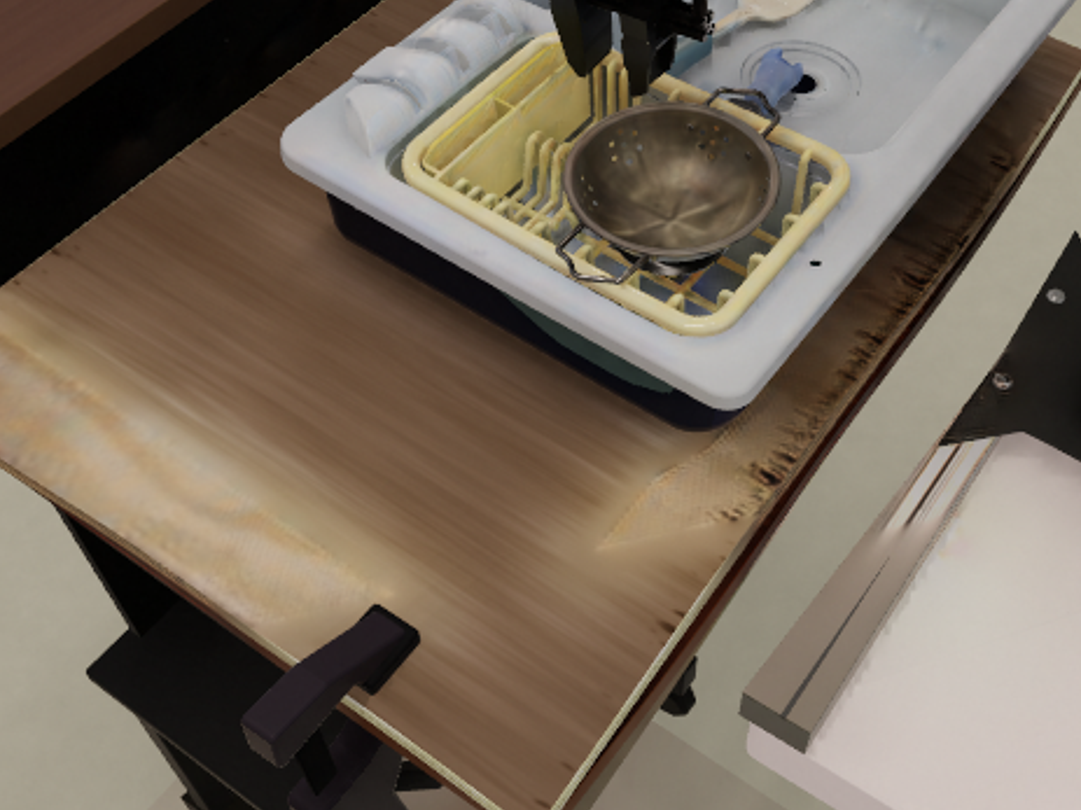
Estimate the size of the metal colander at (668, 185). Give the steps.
True span ≈ 10.0 cm
Edges: (567, 199), (779, 171)
Apparent span = √((779 - 567)² + (199 - 171)²) = 214 px
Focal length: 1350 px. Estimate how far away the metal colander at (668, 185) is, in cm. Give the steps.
Distance = focal length × true span / apparent span = 1350 × 10.0 / 214 = 63.1 cm
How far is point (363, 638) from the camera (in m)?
0.560
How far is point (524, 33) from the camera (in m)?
0.703
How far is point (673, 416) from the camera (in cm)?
63.3
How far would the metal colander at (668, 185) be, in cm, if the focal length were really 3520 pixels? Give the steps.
Distance = focal length × true span / apparent span = 3520 × 10.0 / 214 = 164.5 cm
